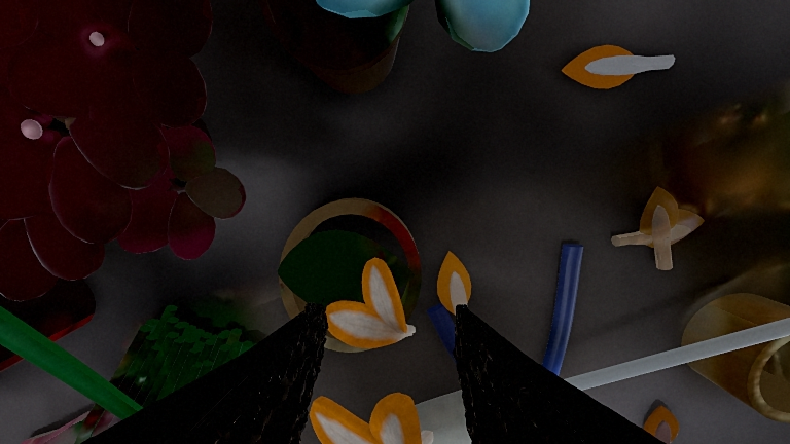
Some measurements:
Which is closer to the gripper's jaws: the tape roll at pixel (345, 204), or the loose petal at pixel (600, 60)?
The tape roll
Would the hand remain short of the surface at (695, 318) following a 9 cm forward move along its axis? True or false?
False
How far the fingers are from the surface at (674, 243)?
Approximately 18.1 cm
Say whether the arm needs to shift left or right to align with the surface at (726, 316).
Right
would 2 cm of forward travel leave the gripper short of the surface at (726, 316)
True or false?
True
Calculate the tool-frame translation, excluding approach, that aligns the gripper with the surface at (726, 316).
Right 20.3 cm and down 4.1 cm
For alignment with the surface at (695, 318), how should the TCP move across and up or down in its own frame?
Right 19.7 cm and down 5.0 cm
